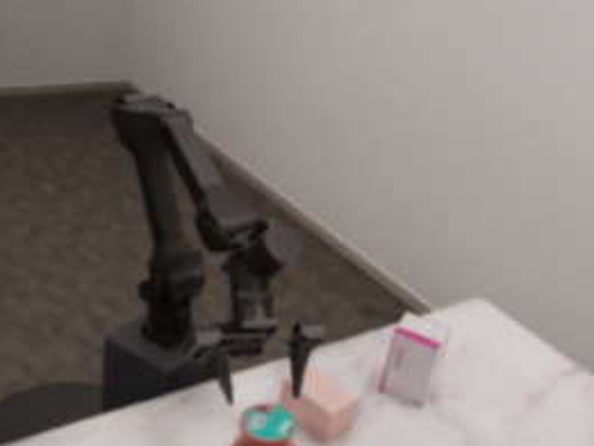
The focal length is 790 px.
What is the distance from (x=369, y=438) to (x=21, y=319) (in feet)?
5.444

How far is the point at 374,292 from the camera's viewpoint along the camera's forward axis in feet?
9.623

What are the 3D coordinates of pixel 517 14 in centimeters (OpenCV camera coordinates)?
(65.3, -61.5, 228.8)

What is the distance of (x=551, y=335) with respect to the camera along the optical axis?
2369 mm

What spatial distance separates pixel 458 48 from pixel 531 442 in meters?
1.593

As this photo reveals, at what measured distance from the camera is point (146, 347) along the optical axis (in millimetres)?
1302

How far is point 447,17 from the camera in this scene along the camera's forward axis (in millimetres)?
2517

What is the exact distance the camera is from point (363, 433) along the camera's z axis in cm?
117.2

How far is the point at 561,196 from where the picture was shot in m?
2.261

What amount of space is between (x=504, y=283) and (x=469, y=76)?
675 millimetres

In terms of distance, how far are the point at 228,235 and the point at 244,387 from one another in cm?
27.7

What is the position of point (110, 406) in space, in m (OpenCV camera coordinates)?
(-0.315, 0.313, 1.367)

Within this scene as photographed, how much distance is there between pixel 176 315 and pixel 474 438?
0.510m

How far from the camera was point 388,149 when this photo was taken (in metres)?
2.853

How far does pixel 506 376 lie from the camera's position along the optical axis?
1344mm

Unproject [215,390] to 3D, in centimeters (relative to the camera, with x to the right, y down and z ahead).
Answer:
(-12.5, 26.0, 122.6)

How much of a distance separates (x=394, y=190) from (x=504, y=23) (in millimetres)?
758

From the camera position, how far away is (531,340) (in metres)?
1.458
